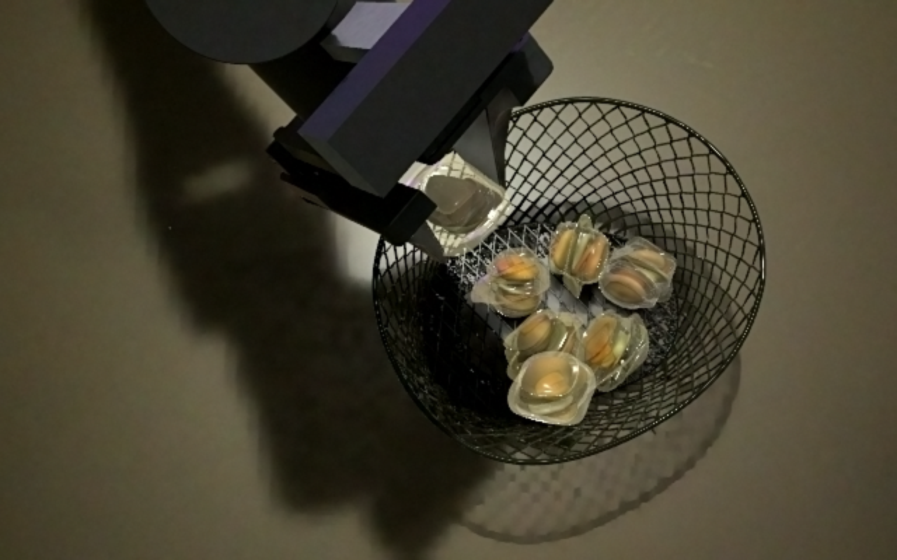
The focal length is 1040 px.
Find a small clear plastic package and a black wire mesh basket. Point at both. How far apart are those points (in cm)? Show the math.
Small clear plastic package: at (506, 277), depth ≈ 58.9 cm
Black wire mesh basket: at (436, 378), depth ≈ 60.8 cm
Difference across the image ≈ 7.1 cm
Depth difference = 60.8 − 58.9 = 1.9 cm
Distance = √(difference across the image² + depth difference²) = √(7.1² + 1.9²) = 7.3 cm
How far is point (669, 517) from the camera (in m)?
0.592
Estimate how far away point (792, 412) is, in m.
0.603
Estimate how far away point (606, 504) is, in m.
0.594
